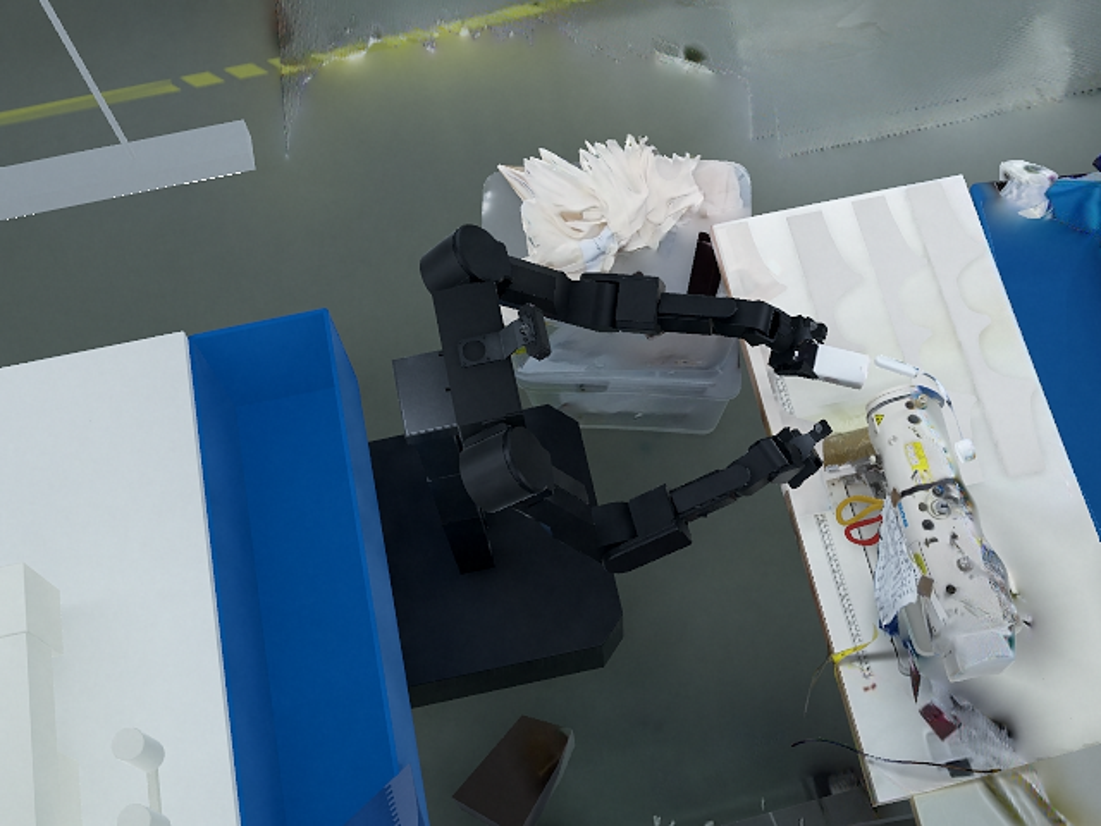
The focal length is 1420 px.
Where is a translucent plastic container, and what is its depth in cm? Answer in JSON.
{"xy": [719, 382], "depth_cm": 333.9}
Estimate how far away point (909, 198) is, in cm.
299.7
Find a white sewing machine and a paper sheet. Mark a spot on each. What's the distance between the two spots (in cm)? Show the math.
White sewing machine: pixel (931, 479), depth ~ 250.6 cm
Paper sheet: pixel (890, 551), depth ~ 257.8 cm
Offset across the image ~ 14.5 cm
Depth offset = 257.8 - 250.6 = 7.2 cm
Straight-line distance = sqrt(offset across the image**2 + depth offset**2) = sqrt(14.5**2 + 7.2**2) = 16.2 cm
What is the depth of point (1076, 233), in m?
3.174
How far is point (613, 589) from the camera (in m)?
3.227
